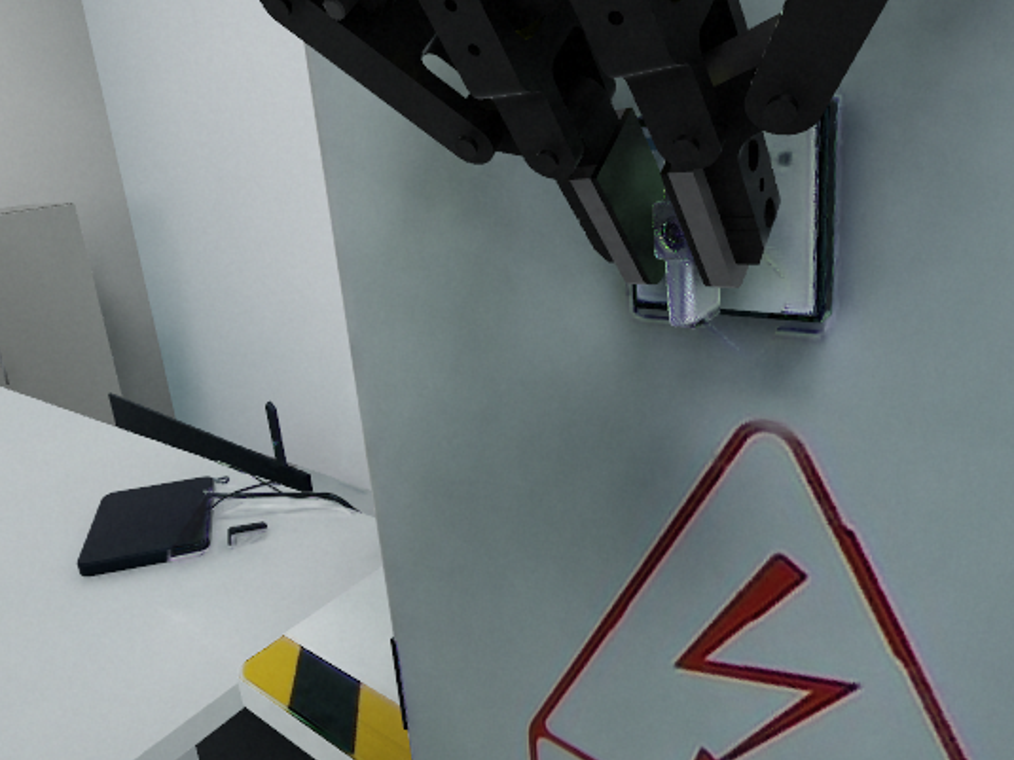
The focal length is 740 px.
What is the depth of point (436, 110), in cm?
15.7
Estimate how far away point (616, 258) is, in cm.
17.2
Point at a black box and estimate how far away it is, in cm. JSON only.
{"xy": [129, 542], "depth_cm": 76.7}
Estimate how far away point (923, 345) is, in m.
0.168
